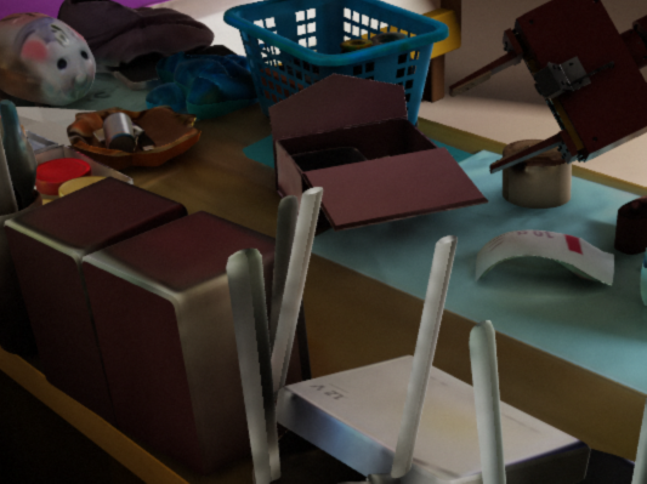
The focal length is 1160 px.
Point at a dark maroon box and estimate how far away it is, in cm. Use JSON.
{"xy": [125, 209], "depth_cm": 84.5}
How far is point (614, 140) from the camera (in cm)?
102.6
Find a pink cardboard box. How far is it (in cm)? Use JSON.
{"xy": [358, 109], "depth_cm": 119.4}
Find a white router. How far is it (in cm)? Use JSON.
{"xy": [438, 434], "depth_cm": 70.6}
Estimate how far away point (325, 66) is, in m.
1.203
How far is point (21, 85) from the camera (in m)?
1.447
